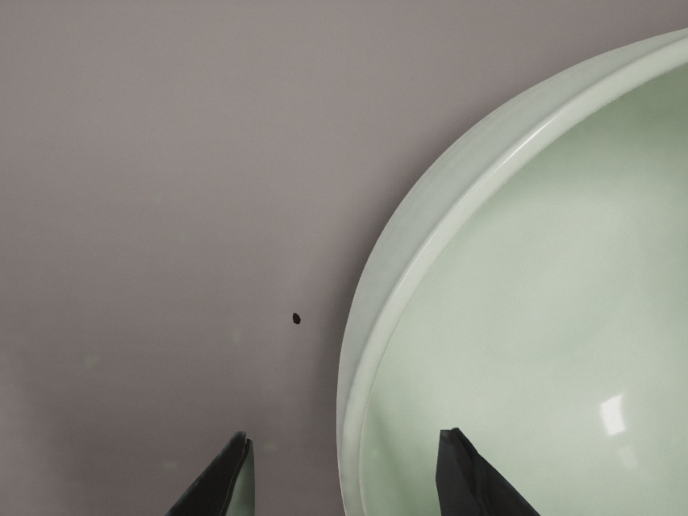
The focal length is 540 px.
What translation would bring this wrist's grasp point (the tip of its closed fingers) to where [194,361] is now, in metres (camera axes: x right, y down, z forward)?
(-0.040, -0.004, 0.058)

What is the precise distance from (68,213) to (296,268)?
54 millimetres

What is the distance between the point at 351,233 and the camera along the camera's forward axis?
135 millimetres

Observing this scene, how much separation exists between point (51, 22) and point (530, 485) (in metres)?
0.16

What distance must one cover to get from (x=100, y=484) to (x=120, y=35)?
119 millimetres

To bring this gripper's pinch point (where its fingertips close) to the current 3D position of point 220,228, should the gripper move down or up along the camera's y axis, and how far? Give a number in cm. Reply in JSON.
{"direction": "up", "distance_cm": 3.8}

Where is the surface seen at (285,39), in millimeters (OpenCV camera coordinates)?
(-12, -46, 114)

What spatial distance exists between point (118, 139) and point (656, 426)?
0.527ft

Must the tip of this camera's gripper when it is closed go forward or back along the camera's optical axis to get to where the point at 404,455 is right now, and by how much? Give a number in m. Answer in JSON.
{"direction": "forward", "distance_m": 0.052}

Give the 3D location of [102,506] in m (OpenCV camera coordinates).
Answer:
(-0.069, 0.071, 0.152)

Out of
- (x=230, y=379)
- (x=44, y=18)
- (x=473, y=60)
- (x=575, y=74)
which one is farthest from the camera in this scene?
(x=230, y=379)

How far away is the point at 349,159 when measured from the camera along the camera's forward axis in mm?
127

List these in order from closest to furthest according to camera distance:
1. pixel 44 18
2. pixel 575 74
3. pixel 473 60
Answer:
pixel 575 74, pixel 44 18, pixel 473 60

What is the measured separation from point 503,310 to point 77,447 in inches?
4.74

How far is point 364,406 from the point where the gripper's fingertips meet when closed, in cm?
0.8

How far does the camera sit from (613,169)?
13.5 cm

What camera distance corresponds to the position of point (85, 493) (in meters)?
0.15

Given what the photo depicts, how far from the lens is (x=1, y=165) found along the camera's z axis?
4.38 inches

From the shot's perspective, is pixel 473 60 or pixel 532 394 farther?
pixel 532 394

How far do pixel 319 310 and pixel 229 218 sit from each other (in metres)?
0.03

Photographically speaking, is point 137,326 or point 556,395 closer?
point 137,326

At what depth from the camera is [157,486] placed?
15.4 cm

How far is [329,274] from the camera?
138 millimetres

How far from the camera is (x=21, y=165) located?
112 millimetres

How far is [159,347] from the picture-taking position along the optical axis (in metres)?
0.14

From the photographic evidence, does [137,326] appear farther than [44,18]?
Yes

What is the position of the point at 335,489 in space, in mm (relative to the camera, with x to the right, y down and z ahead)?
(-3, 72, 169)
